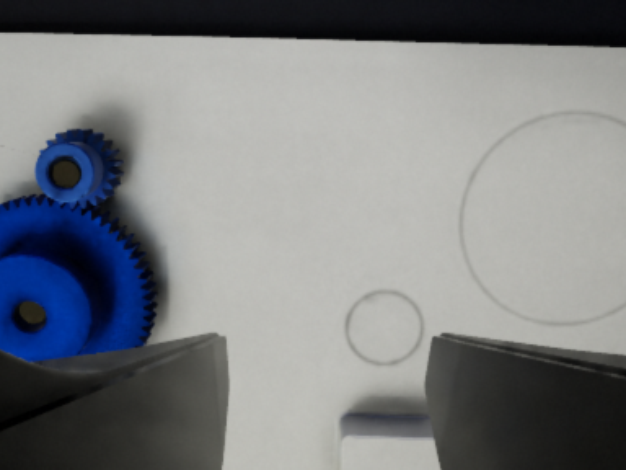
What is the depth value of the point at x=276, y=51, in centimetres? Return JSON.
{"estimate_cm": 20.4}
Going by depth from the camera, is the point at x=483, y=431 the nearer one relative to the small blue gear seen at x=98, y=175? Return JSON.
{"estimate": true}
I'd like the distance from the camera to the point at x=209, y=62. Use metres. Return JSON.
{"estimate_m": 0.205}
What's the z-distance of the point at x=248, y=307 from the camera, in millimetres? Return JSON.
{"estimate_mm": 218}
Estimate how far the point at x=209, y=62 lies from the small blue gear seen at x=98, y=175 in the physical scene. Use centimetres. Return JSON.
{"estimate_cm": 4.5}
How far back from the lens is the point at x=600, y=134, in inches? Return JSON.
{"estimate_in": 8.3}
